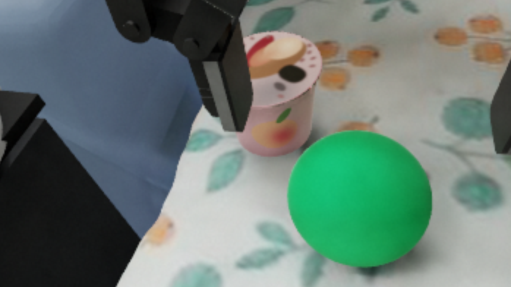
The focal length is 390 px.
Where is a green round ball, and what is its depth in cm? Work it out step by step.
Pixel: (343, 191)
Opposite edges: (359, 130), (359, 266)
Apparent size = 266 - 130 = 136 px
Physical size ≈ 5.6 cm
Depth = focal length · physical size / apparent size = 390 · 5.6 / 136 = 16.1 cm
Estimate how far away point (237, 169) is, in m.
0.24
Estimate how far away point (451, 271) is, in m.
0.18
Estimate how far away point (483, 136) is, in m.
0.21
